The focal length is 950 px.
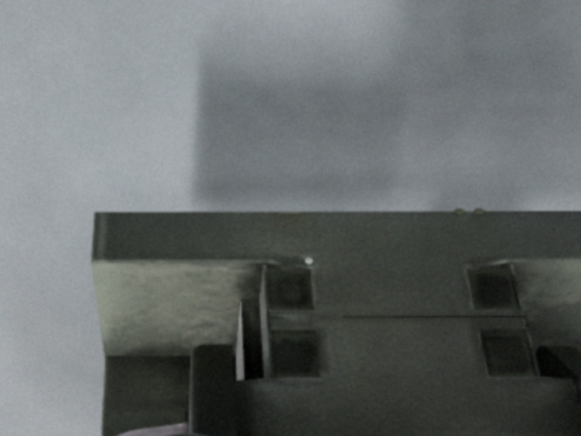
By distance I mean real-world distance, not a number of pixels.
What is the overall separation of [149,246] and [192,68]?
0.041 meters

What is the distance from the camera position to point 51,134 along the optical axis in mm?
192

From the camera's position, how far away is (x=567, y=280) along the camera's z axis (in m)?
0.171

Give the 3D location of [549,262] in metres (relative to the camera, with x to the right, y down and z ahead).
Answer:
(0.044, 0.008, 0.166)

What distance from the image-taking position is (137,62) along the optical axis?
0.590 feet

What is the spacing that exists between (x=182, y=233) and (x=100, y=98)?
0.040m

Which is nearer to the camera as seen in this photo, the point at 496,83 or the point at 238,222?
the point at 238,222

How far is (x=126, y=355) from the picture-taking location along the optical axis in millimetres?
184

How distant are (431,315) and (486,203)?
0.071 meters

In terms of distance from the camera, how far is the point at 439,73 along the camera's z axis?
19.0 centimetres

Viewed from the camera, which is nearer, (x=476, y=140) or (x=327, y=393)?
(x=327, y=393)

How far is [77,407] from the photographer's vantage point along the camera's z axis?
11.03 inches

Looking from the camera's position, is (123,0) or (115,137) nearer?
(123,0)

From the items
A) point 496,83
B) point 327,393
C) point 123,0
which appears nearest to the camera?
point 327,393

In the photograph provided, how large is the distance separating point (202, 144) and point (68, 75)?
3.3 centimetres

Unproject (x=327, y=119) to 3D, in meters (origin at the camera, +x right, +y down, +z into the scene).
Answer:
(0.008, -0.020, 0.196)

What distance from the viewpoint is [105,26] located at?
0.566 ft

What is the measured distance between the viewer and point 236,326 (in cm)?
17.7

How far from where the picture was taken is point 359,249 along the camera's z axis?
0.537 ft

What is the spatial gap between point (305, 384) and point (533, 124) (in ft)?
0.283

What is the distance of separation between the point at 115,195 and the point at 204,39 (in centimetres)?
4.8

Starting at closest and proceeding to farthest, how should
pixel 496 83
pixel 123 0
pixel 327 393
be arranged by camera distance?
pixel 327 393
pixel 123 0
pixel 496 83

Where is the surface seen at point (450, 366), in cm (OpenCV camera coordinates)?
(2.5, 2.3, 15.2)
